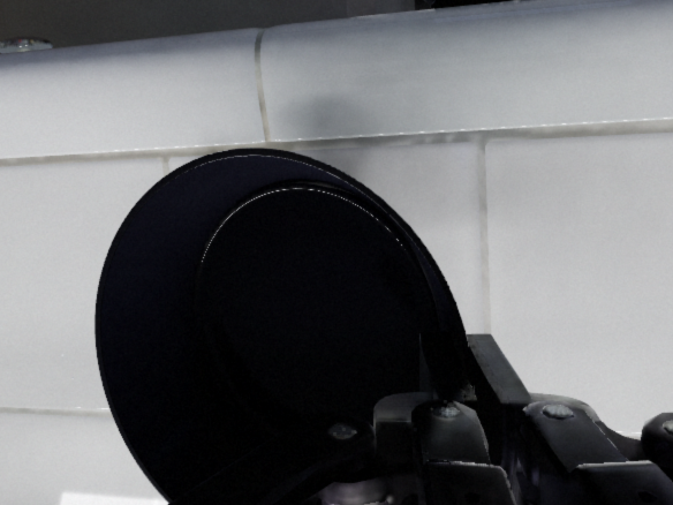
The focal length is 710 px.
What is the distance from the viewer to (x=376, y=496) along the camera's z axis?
0.114m

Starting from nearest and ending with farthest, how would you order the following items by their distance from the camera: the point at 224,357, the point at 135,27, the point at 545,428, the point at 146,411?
1. the point at 545,428
2. the point at 146,411
3. the point at 224,357
4. the point at 135,27

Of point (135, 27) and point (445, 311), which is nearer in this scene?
point (445, 311)

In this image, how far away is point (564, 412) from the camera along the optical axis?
0.121 m

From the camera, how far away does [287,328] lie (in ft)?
0.631

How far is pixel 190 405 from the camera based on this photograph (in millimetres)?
192

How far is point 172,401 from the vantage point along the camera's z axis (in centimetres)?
18.7

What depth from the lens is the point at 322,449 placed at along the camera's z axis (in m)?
0.110

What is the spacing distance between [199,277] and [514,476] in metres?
0.100

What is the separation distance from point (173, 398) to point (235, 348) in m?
0.021

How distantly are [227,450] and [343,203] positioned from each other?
0.074 meters

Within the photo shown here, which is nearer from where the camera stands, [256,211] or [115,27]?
[256,211]

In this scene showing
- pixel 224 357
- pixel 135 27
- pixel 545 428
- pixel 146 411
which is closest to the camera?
pixel 545 428

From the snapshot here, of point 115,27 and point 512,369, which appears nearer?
point 512,369

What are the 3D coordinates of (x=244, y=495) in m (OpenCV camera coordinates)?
(-0.013, 0.033, 0.098)

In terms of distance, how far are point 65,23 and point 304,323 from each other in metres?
1.242

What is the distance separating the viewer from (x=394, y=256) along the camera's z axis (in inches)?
7.12

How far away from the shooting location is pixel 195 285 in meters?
0.194

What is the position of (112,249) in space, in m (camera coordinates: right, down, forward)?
(-0.051, -0.001, 0.160)

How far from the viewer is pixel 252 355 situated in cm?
19.7

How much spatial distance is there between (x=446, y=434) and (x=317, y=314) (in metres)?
0.080

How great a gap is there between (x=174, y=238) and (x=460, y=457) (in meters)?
0.098

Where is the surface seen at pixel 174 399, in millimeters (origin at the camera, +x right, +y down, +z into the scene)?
(-43, 39, 188)
